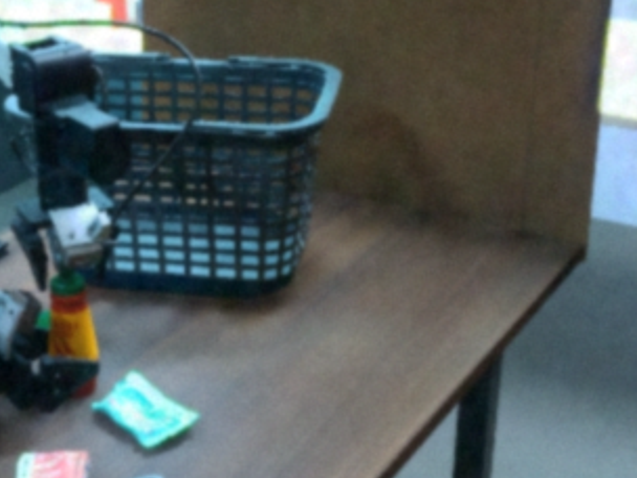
Prompt: How far from the camera would you say the plastic basket @ x=252, y=252 is?
A) 1.72 m B) 2.59 m C) 1.14 m
Response: A

Prompt: Tell me the distance from the viewpoint to the point at x=426, y=68.
A) 2.00 m B) 0.83 m C) 1.29 m D) 0.53 m
Response: A

Prompt: From where this photo was taken, how far away is the point at x=357, y=63?
A) 1.08 m B) 0.56 m C) 2.05 m
Response: C

Prompt: What's the distance from my viewpoint to the point at x=49, y=196?
A) 1.37 m B) 0.89 m
Response: A

Prompt: whats closer to the camera the point at x=514, y=258 or the point at x=7, y=305
A) the point at x=514, y=258 B) the point at x=7, y=305
Response: B

Prompt: how far is the point at x=82, y=403 from the plastic basket @ x=252, y=252 in real life
A) 0.33 m B) 0.49 m
Response: A

